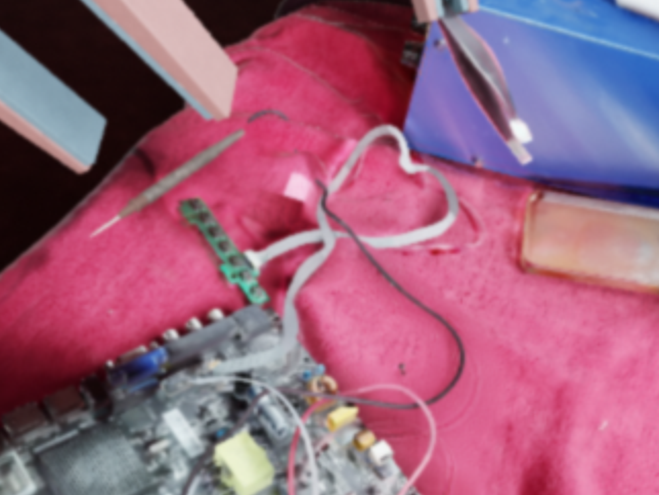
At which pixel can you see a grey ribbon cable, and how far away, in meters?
(324,234), 0.566 meters

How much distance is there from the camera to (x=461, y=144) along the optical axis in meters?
0.61

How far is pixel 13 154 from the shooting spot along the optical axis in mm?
1617

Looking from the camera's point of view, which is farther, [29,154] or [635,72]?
[29,154]

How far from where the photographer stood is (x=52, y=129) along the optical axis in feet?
0.93

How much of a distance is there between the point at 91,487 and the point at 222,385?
86 millimetres

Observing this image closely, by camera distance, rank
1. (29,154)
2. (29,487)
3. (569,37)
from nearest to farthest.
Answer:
(29,487) < (569,37) < (29,154)

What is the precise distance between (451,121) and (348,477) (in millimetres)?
260

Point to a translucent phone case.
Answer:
(631, 256)

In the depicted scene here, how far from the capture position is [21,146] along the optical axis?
1.63 metres

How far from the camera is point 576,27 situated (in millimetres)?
535

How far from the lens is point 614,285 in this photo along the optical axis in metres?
0.57

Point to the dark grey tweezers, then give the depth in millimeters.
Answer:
[465,54], 381 millimeters

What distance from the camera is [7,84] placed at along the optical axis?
274 millimetres

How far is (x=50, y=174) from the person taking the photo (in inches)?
62.92

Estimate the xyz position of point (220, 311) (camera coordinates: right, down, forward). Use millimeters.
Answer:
(-61, 37, 505)

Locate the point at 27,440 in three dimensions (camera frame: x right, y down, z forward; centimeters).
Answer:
(-14.6, 9.5, 44.7)

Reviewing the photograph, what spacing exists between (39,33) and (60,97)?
65.74 inches

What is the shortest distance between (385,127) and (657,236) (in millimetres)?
207

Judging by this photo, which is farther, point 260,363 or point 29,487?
point 260,363
